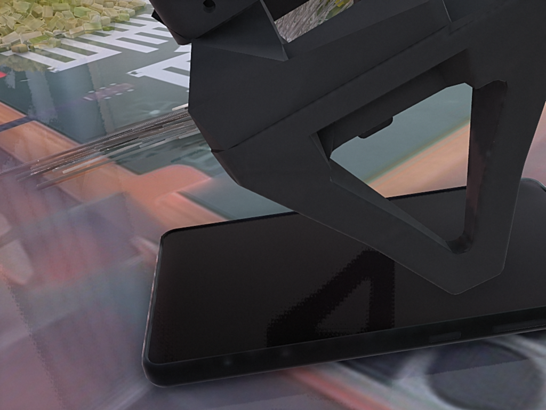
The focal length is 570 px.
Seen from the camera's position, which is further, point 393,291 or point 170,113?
point 170,113

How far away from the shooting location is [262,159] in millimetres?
100

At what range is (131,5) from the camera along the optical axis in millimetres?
787

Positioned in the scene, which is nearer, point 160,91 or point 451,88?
point 451,88

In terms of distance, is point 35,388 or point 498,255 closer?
point 498,255

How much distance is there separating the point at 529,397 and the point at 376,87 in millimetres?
114

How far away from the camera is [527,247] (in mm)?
206

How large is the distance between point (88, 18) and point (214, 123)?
2.208ft

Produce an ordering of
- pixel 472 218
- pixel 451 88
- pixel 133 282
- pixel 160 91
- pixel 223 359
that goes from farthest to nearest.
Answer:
pixel 160 91 > pixel 451 88 > pixel 133 282 > pixel 223 359 > pixel 472 218

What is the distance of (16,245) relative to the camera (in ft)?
0.885

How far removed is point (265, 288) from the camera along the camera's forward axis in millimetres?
203

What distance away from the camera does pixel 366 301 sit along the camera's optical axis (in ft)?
0.627

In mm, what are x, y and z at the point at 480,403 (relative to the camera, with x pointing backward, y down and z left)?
(-163, 56, -59)

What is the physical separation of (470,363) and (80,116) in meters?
0.338

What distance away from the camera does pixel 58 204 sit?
0.302 m

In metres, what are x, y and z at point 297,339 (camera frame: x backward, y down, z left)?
(-0.179, 0.042, -0.008)

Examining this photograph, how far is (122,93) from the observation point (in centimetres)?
45.9

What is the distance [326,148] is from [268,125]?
1.6cm

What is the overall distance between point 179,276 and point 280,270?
38 millimetres

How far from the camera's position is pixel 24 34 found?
66.2cm

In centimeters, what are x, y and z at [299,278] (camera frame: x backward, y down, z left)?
(-20.6, 2.7, -0.9)

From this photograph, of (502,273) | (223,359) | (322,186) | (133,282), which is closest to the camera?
(322,186)
